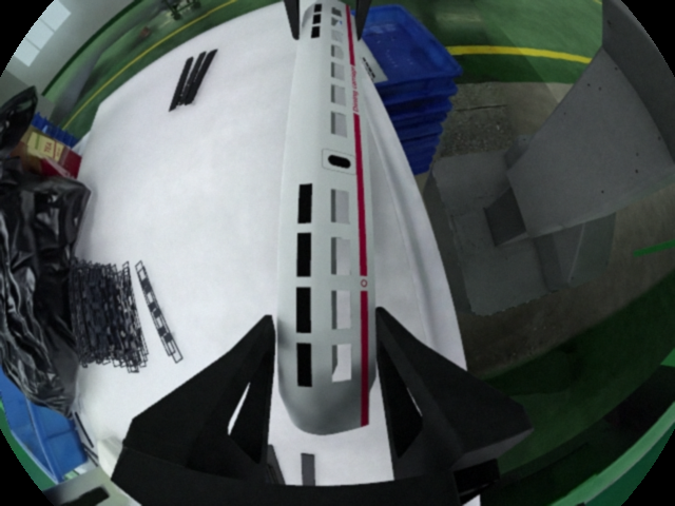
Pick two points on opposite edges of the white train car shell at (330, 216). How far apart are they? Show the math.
Actual span ~ 4.2 cm
Edges: (279, 218), (372, 216)
Span in pixels = sqrt((372 - 279)**2 + (218 - 216)**2) = 93 px
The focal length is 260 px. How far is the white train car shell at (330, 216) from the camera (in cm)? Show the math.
Depth = focal length * actual span / span in pixels = 260 * 4.2 / 93 = 11.7 cm
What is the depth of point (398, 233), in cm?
15.4
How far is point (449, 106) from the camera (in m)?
0.56
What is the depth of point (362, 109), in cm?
13.2
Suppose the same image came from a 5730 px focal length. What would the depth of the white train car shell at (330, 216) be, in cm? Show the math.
Depth = focal length * actual span / span in pixels = 5730 * 4.2 / 93 = 258.8 cm
